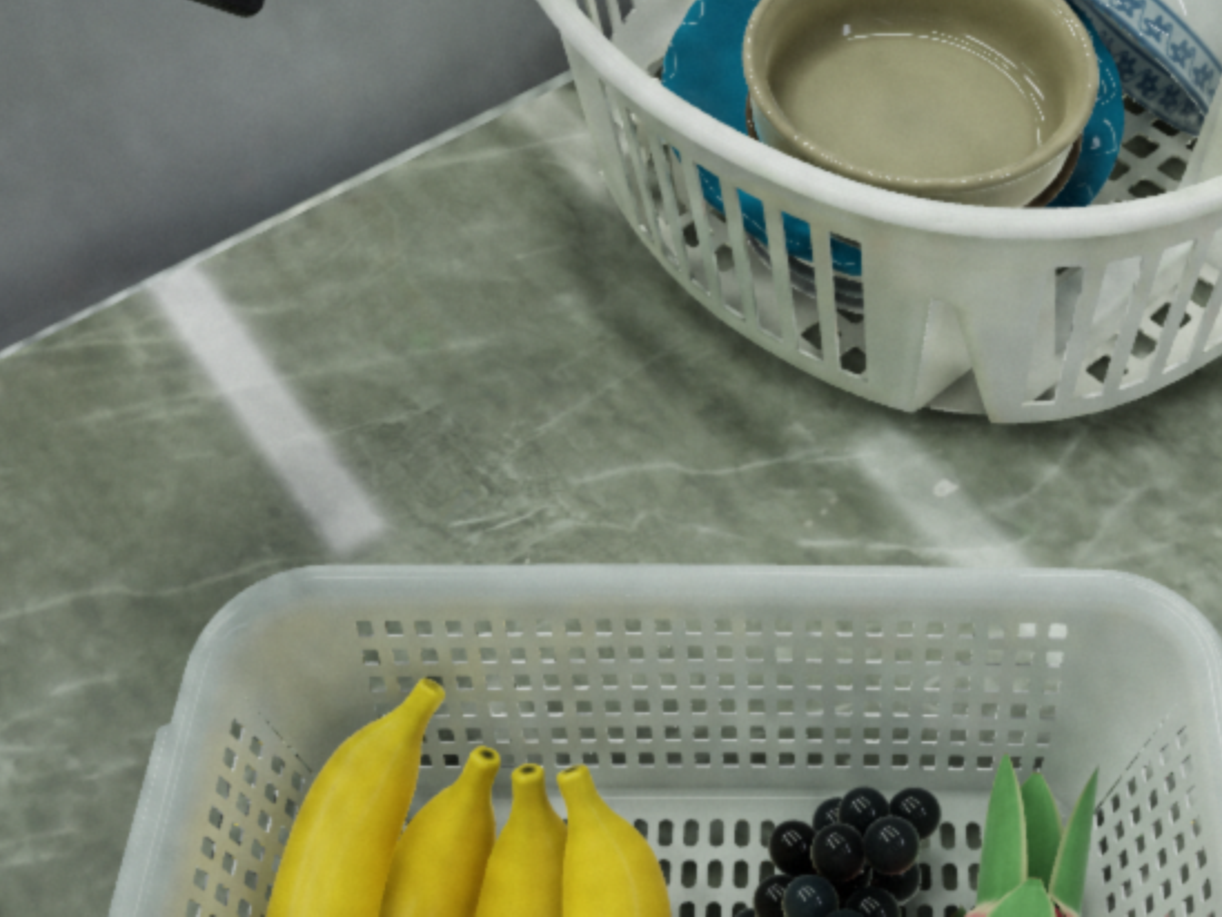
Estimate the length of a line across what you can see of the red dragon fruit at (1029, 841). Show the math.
True size ≈ 3.5 cm
Opposite edges: (984, 835), (1088, 850)
Size in the image = √((1088 - 984)² + (850 - 835)²) = 105 px
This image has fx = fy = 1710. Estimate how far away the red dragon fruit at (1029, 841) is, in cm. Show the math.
Distance = focal length · true size / size in the image = 1710 · 3.5 / 105 = 57.0 cm
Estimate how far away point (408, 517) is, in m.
0.742
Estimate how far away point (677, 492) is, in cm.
74.4
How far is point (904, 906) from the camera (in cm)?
61.8
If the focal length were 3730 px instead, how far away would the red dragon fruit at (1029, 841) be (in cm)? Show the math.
Distance = focal length · true size / size in the image = 3730 · 3.5 / 105 = 124.3 cm
